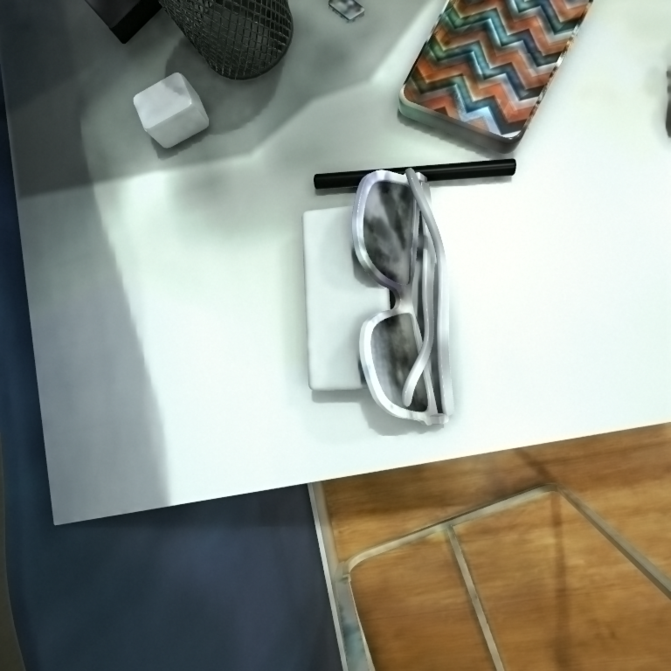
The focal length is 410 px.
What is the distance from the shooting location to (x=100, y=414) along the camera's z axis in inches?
11.62

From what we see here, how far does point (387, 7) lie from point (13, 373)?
36.6cm

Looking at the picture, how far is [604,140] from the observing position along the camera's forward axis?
250 mm

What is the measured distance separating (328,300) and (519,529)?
91.5 centimetres

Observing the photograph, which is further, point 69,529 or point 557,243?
point 69,529

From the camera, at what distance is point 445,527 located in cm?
93.4

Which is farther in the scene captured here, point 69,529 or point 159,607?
point 159,607

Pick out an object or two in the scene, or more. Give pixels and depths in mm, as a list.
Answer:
- small white block (175, 114): 275 mm
- small grey rectangle (345, 10): 284 mm
- black marker pen (501, 170): 250 mm
- white sunglasses (393, 243): 244 mm
- wire pen cup (221, 36): 297 mm

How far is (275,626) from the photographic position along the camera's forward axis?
0.609 m

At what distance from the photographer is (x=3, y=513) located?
0.429 feet

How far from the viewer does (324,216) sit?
9.79 inches

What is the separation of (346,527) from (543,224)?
0.913 metres

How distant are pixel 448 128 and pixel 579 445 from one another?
2.913 ft

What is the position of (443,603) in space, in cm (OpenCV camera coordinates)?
(24.5, 60.8, 93.8)

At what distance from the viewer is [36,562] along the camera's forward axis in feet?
0.926

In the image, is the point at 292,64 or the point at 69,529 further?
the point at 69,529

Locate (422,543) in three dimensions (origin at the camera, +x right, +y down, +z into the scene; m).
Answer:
(0.201, 0.482, 0.957)

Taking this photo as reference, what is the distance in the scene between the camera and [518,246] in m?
0.253
